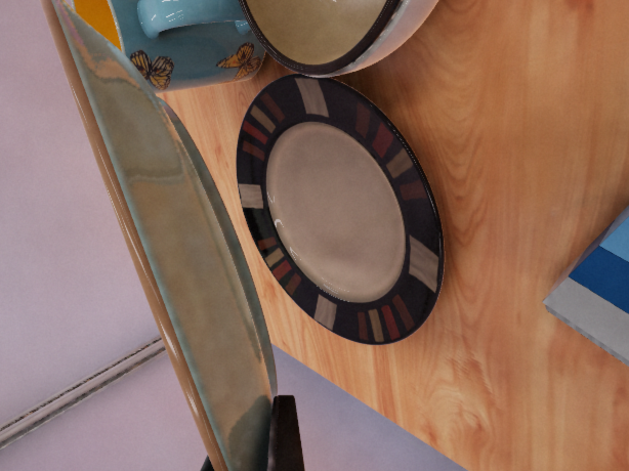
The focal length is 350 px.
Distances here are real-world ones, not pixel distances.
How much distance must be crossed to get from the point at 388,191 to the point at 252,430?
0.625 feet

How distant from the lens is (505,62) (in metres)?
0.169

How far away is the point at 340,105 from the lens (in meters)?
0.224

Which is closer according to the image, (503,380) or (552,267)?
(552,267)

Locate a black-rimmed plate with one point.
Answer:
(325, 179)

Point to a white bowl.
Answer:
[414, 10]

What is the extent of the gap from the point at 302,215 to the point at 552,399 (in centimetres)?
22.6

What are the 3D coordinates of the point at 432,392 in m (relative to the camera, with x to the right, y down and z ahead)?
(0.101, 0.135, 0.299)

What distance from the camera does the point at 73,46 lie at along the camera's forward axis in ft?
0.204

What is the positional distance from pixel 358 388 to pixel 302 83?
0.318 m

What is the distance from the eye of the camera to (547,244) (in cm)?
18.7

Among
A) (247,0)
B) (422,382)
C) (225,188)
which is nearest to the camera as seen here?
(247,0)

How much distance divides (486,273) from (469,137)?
3.35 inches

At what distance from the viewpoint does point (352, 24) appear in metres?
0.186

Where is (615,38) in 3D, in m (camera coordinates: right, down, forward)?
(0.119, -0.078, 0.139)

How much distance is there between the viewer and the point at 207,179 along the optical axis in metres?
0.094

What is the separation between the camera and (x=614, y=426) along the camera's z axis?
19.9 cm

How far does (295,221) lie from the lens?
336 mm

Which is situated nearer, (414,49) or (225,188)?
(414,49)
